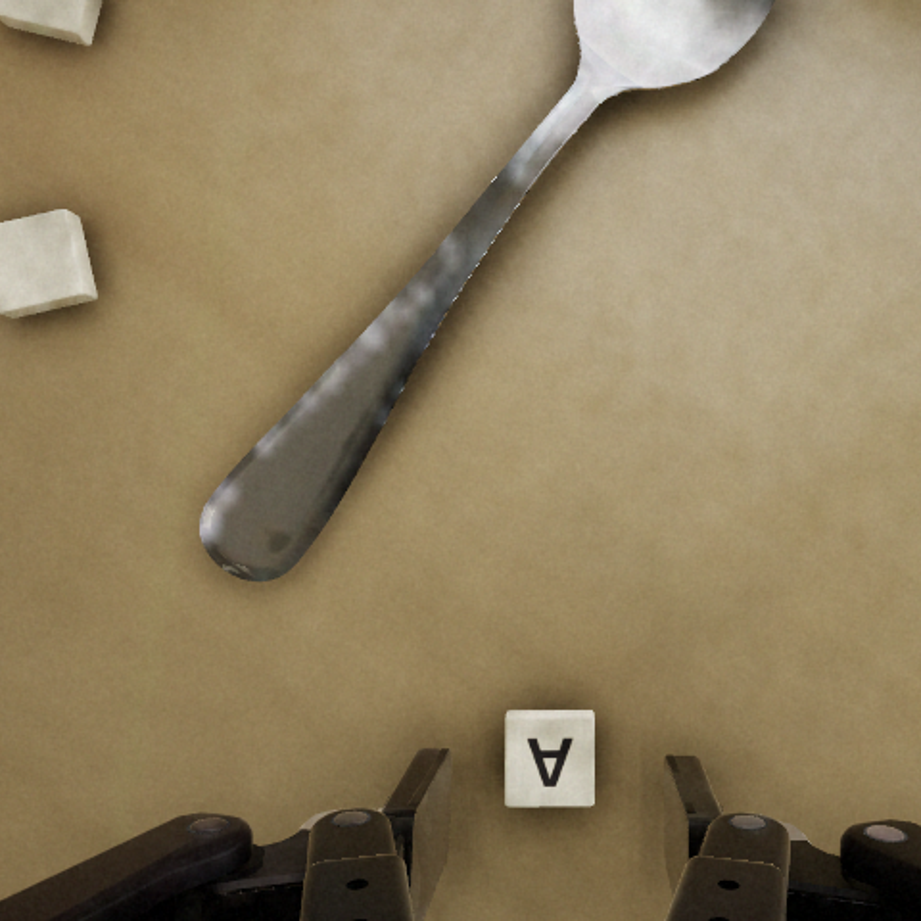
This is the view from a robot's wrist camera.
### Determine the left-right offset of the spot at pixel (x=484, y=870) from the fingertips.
Left by 0.017 m.

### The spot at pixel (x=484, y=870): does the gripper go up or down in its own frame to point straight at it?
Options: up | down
down

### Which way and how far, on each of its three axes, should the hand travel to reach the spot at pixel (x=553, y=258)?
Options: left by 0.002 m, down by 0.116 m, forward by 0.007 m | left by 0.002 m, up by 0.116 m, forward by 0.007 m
left by 0.002 m, up by 0.116 m, forward by 0.007 m

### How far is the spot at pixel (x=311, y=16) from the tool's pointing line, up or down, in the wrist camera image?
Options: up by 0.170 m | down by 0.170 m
up by 0.170 m

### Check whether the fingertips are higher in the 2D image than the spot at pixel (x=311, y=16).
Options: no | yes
no

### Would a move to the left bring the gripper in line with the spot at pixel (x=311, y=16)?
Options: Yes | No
Yes

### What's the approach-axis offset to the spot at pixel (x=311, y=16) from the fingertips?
0.005 m.

